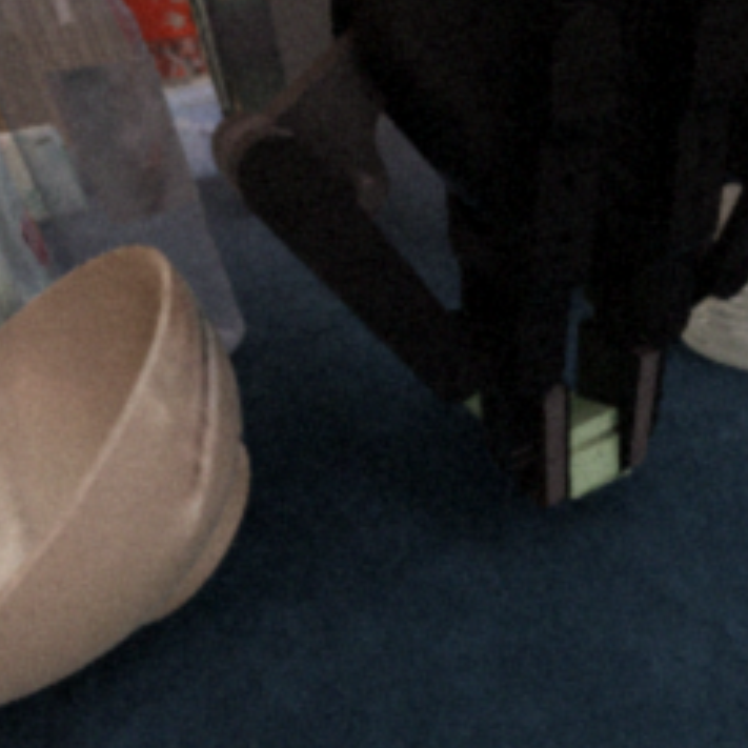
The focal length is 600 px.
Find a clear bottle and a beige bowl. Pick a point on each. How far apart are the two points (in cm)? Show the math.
Clear bottle: at (71, 77), depth ≈ 20.0 cm
Beige bowl: at (36, 569), depth ≈ 9.4 cm
Offset in the image plane ≈ 14.8 cm
Depth offset = 20.0 - 9.4 = 10.6 cm
Distance = √(offset in the image plane² + depth offset²) = √(14.8² + 10.6²) = 18.2 cm
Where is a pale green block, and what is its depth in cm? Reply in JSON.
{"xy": [601, 440], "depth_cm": 15.2}
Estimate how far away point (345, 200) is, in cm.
8.7
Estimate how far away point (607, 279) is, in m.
0.143
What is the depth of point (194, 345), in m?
0.123
